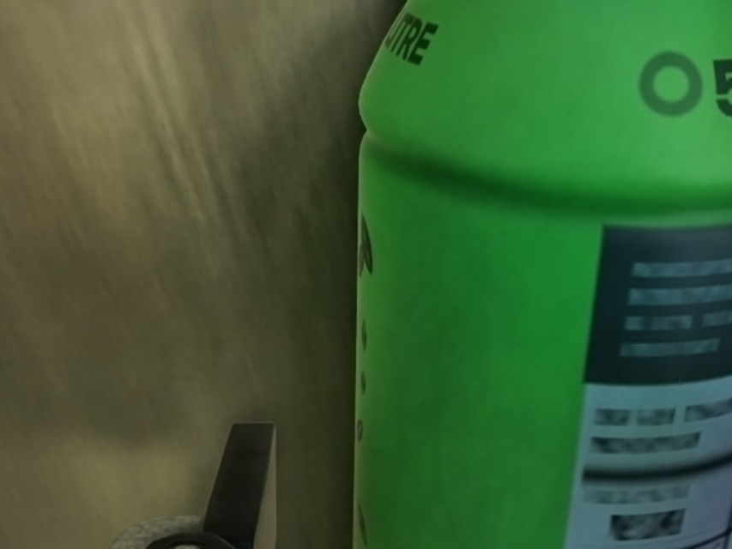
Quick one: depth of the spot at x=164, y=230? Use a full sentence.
The spot at x=164, y=230 appears at a camera distance of 162mm.

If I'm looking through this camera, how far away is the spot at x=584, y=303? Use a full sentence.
The distance from the camera to the spot at x=584, y=303 comes out to 112mm.

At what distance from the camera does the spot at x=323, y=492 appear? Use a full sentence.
The estimated depth of the spot at x=323, y=492 from the camera is 194mm.

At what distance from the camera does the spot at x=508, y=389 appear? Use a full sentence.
In camera coordinates, the spot at x=508, y=389 has a depth of 120mm.

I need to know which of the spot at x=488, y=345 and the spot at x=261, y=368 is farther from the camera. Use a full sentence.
Checking the spot at x=488, y=345 against the spot at x=261, y=368, the farther from the camera turns out to be the spot at x=261, y=368.

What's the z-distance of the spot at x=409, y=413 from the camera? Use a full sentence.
Relative to the camera, the spot at x=409, y=413 sits at a depth of 132mm.

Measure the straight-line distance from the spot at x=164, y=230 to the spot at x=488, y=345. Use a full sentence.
A straight line from the spot at x=164, y=230 to the spot at x=488, y=345 would be 68mm long.

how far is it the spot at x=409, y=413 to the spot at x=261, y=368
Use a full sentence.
Between the spot at x=409, y=413 and the spot at x=261, y=368, the distance is 53mm.

